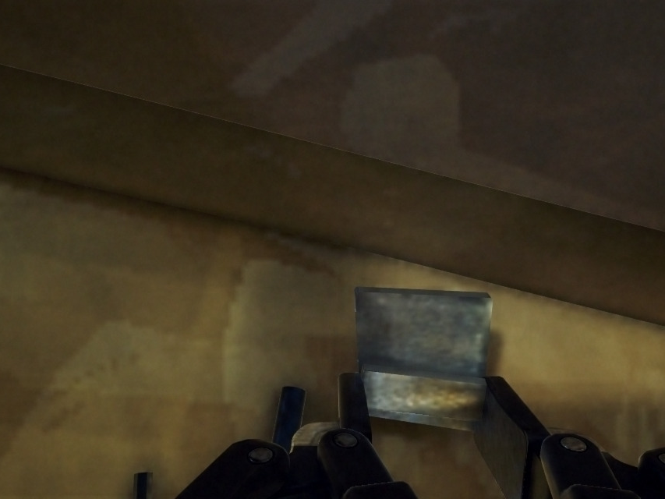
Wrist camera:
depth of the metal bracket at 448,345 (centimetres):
15.7
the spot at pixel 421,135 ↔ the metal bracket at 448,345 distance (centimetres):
6.1
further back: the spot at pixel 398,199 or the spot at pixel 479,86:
spot at pixel 398,199
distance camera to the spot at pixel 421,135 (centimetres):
13.3
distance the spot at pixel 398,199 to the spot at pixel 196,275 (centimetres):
7.7
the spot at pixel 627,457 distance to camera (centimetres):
19.9
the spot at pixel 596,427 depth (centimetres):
20.1
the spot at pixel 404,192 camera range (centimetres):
17.1
